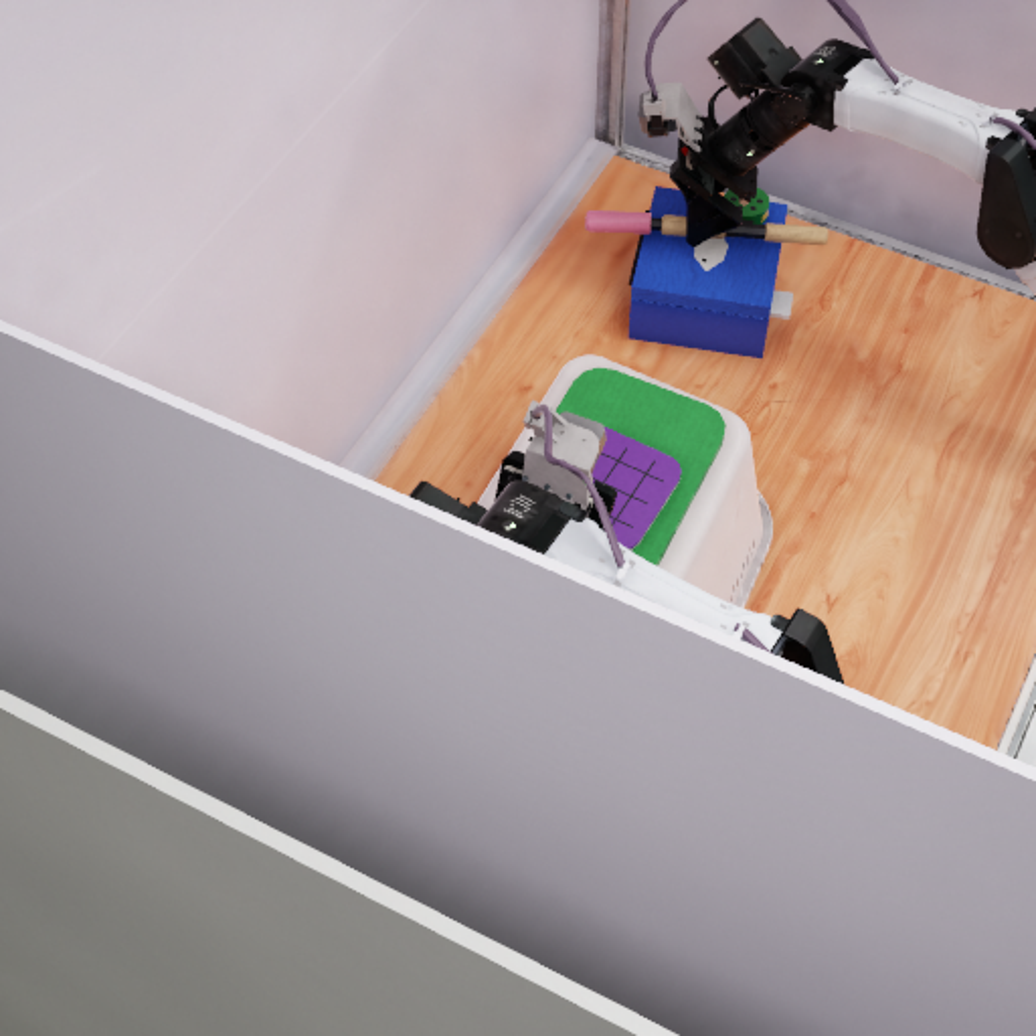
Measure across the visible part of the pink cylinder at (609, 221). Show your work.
Physical size ≈ 7.5 cm
Edge pixels: (585, 220), (651, 223)
Size in the image = √((651 - 585)² + (223 - 220)²) = 66 px
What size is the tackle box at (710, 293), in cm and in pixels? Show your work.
Physical size ≈ 18.0 cm
Edge pixels: (631, 286), (791, 301)
Size in the image = √((791 - 631)² + (301 - 286)²) = 161 px
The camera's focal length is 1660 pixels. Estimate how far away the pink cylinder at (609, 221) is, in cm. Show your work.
Depth = focal length × physical size / size in the image = 1660 × 7.5 / 66 = 188.6 cm
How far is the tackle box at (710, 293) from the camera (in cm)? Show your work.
Depth = focal length × physical size / size in the image = 1660 × 18.0 / 161 = 185.6 cm
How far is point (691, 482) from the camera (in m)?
1.572
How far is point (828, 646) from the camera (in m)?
1.220
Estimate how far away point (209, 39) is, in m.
1.279
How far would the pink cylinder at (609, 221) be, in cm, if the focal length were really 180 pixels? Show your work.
Depth = focal length × physical size / size in the image = 180 × 7.5 / 66 = 20.5 cm
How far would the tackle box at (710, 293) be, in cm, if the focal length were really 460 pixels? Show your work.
Depth = focal length × physical size / size in the image = 460 × 18.0 / 161 = 51.4 cm
